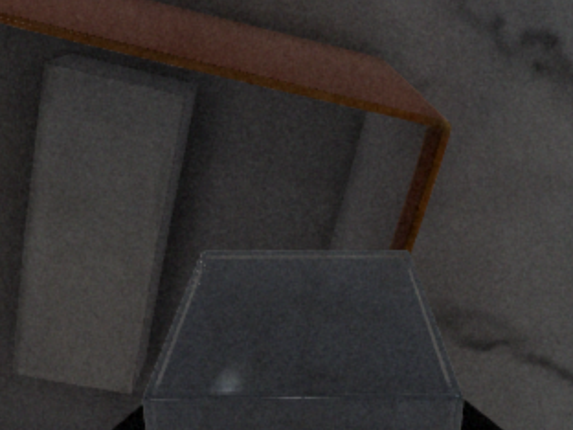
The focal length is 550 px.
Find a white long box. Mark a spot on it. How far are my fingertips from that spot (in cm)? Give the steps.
Where the fingertips would meet: at (304, 399), depth ~ 10.9 cm
White long box: at (90, 289), depth ~ 24.1 cm
Ahead = object depth - fingertip depth = 24.1 - 10.9 = 13.2 cm
Right of the fingertips ~ -9.3 cm
Down from the fingertips ~ 0.8 cm
Straight-line distance = sqrt(ahead**2 + right**2 + down**2) = sqrt(13.2**2 + (-9.3)**2 + 0.8**2) = 16.2 cm
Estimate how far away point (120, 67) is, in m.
0.233
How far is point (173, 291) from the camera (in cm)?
27.1
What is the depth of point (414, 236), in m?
0.141
